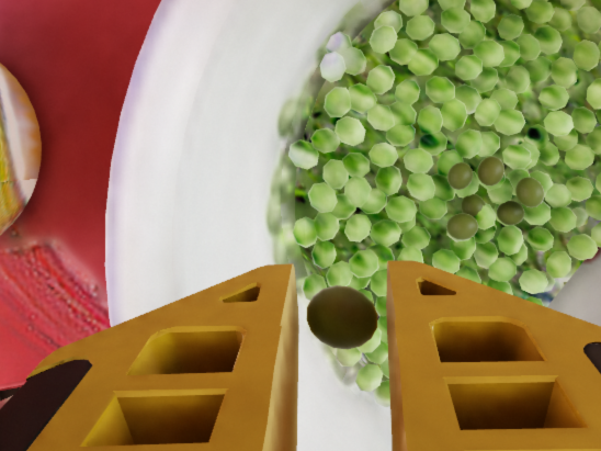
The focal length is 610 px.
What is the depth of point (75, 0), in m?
0.248
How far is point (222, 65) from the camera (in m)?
0.151
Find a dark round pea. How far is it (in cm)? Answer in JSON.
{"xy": [348, 323], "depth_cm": 8.9}
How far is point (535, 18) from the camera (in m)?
0.233
